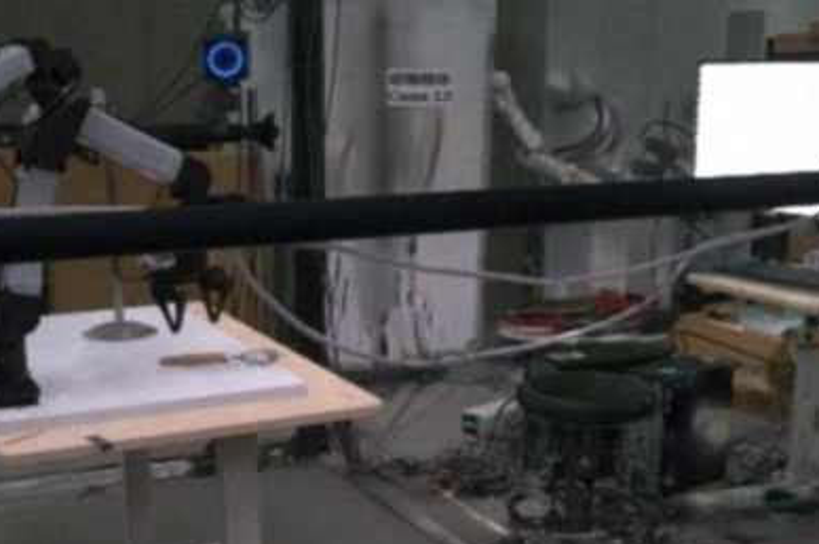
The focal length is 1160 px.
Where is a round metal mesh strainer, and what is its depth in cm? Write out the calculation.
Location: (218, 359)
Edge pixels: (164, 357), (280, 357)
Size in pixels = 280 - 164 = 116 px
True size ~ 20.3 cm
Depth = focal length * true size / size in pixels = 1160 * 20.3 / 116 = 203.0 cm
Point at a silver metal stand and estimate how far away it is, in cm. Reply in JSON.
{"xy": [127, 329], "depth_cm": 224.4}
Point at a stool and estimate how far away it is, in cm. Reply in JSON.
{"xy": [621, 397], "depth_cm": 252.2}
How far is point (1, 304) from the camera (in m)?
1.796
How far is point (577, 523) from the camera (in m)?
2.664
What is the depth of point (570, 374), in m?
2.716
